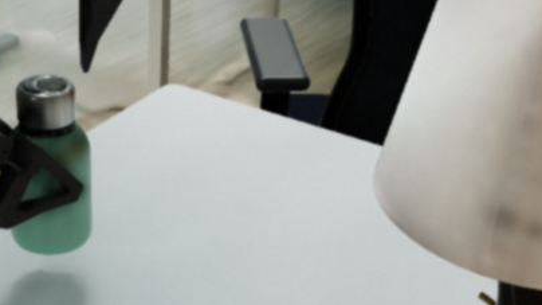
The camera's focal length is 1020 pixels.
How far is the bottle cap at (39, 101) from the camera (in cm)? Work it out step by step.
Physical size ~ 4.3 cm
Opposite edges: (16, 101), (74, 101)
Size in pixels = 74 - 16 = 58 px
Depth = focal length * physical size / size in pixels = 1020 * 4.3 / 58 = 75.6 cm
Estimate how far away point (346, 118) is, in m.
1.513
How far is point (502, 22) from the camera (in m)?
0.479
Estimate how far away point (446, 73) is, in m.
0.510
